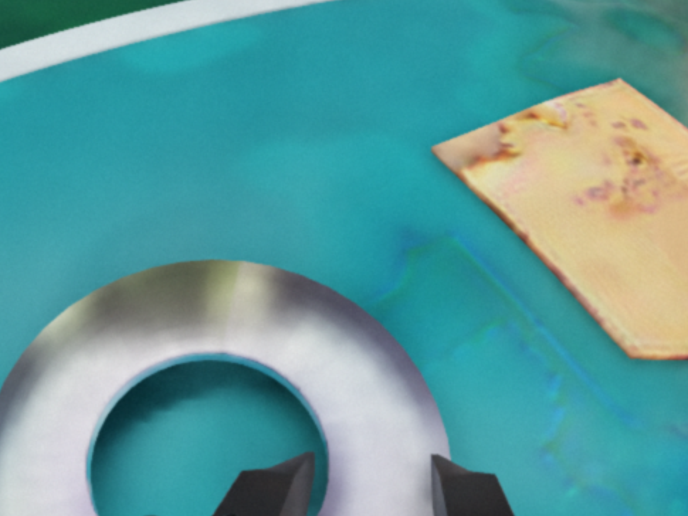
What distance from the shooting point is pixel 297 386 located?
0.160 metres

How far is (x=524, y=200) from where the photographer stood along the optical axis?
250mm

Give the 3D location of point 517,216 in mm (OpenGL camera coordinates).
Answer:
(77, 18, -243)

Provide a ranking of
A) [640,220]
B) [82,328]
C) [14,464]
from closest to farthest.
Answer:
[14,464]
[82,328]
[640,220]

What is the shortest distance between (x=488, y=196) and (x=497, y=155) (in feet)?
0.102

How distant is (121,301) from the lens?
0.563 feet

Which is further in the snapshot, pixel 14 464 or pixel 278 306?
pixel 278 306

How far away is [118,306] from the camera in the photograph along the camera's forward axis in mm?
170

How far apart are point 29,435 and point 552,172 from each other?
0.248 m

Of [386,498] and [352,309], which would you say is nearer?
[386,498]

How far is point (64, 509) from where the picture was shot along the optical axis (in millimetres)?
126

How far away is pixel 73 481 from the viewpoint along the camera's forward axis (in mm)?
132

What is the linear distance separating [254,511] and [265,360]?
0.216 ft

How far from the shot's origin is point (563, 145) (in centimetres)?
27.8

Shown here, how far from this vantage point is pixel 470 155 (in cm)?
26.7

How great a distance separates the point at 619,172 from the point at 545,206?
58 mm

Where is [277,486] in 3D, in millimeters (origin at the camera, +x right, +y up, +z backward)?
(-15, -49, -113)

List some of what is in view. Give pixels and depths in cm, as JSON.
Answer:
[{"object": "tan card", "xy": [684, 223], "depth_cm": 24.7}]
